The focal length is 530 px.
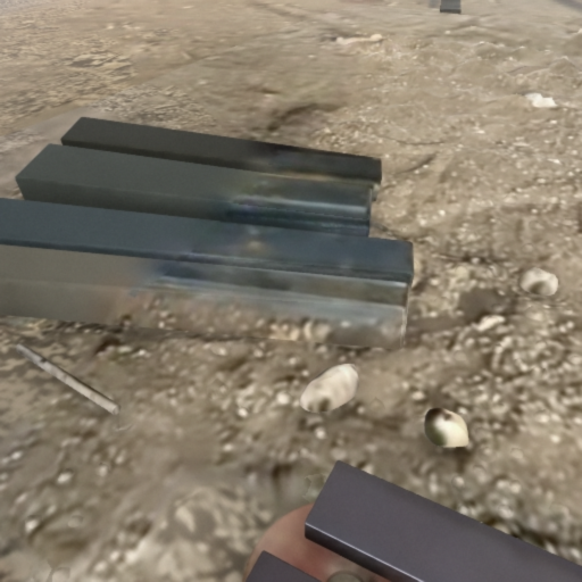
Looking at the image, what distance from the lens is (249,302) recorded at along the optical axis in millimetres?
228

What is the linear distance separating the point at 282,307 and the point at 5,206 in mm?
174

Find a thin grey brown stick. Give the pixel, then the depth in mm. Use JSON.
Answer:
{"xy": [47, 365], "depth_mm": 218}

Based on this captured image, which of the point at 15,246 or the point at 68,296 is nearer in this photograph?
the point at 68,296

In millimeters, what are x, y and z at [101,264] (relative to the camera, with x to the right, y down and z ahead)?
(-89, -13, 248)

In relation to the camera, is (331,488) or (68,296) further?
(68,296)

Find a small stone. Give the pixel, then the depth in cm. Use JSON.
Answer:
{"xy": [442, 429], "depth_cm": 18.4}

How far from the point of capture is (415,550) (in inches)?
5.89

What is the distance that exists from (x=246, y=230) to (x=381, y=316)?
0.09 metres

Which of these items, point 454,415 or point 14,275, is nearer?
point 454,415

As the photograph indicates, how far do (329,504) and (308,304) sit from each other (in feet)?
0.29

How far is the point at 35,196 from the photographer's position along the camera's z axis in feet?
1.05

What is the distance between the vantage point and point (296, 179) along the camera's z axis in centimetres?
30.9

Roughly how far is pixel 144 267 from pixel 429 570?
170mm

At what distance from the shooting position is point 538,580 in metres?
0.14

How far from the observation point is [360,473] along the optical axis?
0.17 metres

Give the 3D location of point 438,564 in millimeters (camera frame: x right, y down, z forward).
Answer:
(41, 76, 146)

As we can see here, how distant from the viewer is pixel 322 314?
8.89 inches

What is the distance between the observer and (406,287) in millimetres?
233
